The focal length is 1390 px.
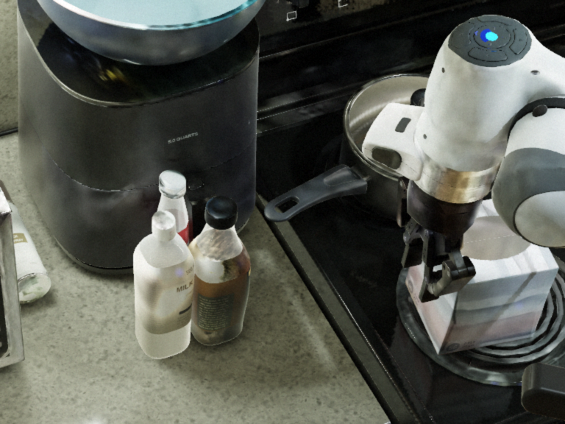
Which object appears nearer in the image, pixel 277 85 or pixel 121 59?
pixel 121 59

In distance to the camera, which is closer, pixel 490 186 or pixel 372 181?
pixel 490 186

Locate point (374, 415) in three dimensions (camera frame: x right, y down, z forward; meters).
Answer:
(0.105, 0.234, 1.597)

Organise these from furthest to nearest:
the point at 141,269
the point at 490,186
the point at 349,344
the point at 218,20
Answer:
the point at 349,344, the point at 141,269, the point at 218,20, the point at 490,186

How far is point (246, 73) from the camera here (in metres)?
1.561

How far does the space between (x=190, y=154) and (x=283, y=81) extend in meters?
0.273

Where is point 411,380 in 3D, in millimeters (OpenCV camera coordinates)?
(146, 191, 1573)

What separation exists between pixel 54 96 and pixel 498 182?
567mm

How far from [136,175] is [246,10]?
0.829ft

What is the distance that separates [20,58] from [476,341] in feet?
2.040

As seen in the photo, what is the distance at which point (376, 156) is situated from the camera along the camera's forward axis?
4.349 ft

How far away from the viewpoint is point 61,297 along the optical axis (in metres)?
1.675

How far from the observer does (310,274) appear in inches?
66.70

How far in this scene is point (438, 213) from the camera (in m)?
1.336

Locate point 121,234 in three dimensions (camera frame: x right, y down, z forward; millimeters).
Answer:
(-190, 27, 1643)

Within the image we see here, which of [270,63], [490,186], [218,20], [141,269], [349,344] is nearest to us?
[490,186]

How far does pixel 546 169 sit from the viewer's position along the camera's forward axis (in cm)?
115.4

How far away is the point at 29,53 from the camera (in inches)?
61.72

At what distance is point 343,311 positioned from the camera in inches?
64.16

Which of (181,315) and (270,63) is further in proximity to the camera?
(270,63)

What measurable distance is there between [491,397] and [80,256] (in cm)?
51.8

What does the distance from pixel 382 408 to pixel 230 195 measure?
0.315 m

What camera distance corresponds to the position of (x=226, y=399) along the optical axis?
1596mm
